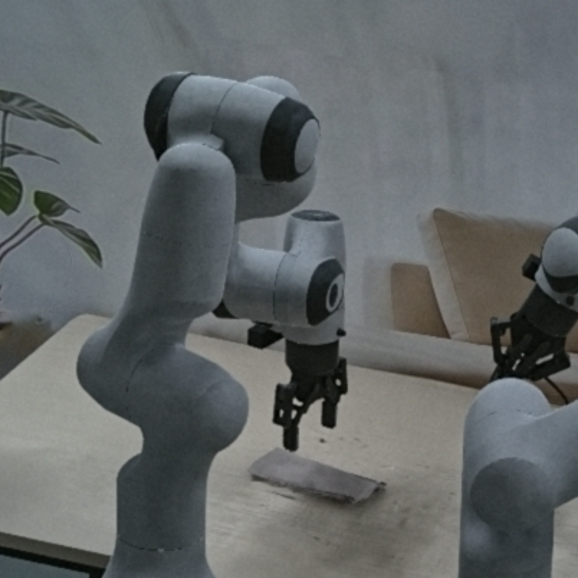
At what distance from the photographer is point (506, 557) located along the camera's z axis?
10.120 feet

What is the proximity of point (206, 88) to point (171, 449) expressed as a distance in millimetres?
433

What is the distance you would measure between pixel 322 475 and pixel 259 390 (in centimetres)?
33.7

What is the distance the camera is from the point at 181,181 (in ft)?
10.269

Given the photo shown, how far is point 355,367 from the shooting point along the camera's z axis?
13.679ft

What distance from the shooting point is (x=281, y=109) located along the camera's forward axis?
124.91 inches

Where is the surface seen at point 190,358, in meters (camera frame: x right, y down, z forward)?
(-0.117, 0.083, 3.186)

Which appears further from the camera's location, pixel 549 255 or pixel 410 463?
pixel 410 463

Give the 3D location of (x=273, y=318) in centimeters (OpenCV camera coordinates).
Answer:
(-2.0, 3.9, 354.9)

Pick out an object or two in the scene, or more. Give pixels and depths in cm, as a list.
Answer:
- grey pouch (318,483): 376.5 cm

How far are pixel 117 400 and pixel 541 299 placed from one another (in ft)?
2.117

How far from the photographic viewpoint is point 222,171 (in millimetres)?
3142

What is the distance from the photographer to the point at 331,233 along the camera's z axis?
11.762ft

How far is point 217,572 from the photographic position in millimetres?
3543

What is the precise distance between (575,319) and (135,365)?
2.206 feet

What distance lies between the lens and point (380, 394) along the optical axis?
4.076 meters

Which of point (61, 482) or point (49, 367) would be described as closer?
point (61, 482)

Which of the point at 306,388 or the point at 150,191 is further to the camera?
the point at 306,388
